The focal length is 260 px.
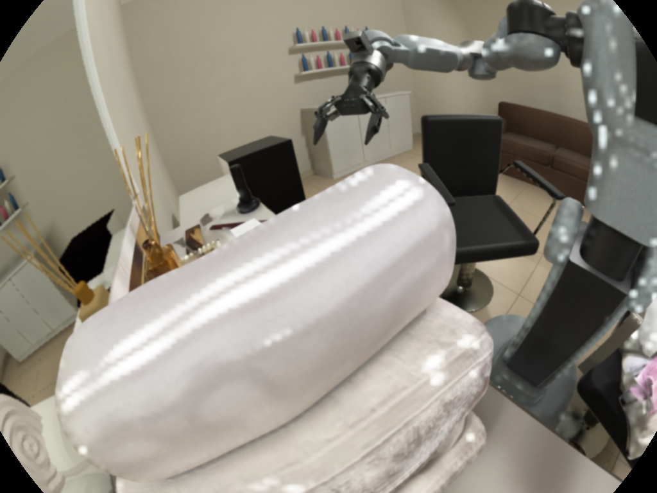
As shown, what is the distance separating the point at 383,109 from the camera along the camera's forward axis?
387 millimetres

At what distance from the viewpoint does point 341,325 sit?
8.3 cm

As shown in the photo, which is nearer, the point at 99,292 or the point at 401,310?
the point at 401,310

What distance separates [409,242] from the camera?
0.094 m

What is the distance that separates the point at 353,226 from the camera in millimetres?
92

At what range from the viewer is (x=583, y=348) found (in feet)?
1.246

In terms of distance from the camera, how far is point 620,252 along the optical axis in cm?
23.6

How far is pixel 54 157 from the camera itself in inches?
6.47

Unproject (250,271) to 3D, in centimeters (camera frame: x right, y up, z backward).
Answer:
(-2.5, -0.8, -8.1)

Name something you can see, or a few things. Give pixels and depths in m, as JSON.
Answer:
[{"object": "amber reed diffuser", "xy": [155, 255], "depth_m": 0.281}, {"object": "rolled white towel", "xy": [149, 350], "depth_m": 0.064}, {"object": "black stand", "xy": [251, 203], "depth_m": 0.634}]

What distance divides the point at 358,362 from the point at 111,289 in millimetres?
300

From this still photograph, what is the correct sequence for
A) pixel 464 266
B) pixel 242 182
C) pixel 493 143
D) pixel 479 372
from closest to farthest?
pixel 479 372
pixel 242 182
pixel 493 143
pixel 464 266

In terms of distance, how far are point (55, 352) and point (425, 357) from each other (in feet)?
0.762

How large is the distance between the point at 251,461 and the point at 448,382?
0.316 ft

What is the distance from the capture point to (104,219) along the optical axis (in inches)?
11.24

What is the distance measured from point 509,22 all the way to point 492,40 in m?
0.121

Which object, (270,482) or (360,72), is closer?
(270,482)

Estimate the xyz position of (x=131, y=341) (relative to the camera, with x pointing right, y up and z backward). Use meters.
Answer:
(-0.065, -0.031, -0.065)
